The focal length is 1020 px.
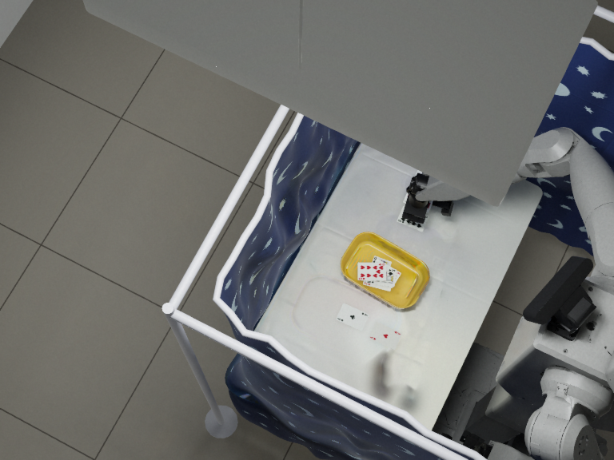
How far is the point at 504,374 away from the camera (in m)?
2.41

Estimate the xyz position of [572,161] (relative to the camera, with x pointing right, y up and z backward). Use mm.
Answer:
(655, 168, -2503)

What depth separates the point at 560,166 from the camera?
8.412 ft

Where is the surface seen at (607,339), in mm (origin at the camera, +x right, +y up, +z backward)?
(623, -228, -2107)

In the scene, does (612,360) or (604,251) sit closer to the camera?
(612,360)

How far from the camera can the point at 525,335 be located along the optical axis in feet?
7.55

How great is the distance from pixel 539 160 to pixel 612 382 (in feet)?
2.35

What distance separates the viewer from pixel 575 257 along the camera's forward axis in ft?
6.82

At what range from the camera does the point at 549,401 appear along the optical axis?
7.058 ft

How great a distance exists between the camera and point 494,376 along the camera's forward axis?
3505 mm

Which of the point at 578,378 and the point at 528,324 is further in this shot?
the point at 528,324

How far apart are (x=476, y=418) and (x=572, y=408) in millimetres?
1146

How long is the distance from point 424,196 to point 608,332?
2.805 ft

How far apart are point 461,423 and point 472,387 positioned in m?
0.13

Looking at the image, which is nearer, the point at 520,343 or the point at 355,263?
the point at 520,343

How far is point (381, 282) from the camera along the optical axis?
3.08 m

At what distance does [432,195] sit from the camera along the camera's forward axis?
9.309 ft
